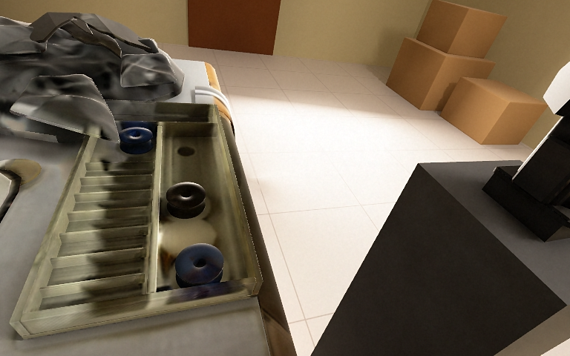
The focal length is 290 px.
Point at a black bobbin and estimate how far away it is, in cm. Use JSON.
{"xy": [191, 199], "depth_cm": 16.0}
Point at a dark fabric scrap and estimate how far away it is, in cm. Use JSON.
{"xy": [53, 18], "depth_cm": 25.8}
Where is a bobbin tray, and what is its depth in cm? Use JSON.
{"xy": [123, 274], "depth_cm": 12.9}
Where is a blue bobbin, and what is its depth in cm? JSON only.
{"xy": [139, 143], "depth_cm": 19.2}
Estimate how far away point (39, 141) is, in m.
0.195
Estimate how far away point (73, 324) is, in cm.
10.8
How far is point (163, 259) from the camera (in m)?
0.138
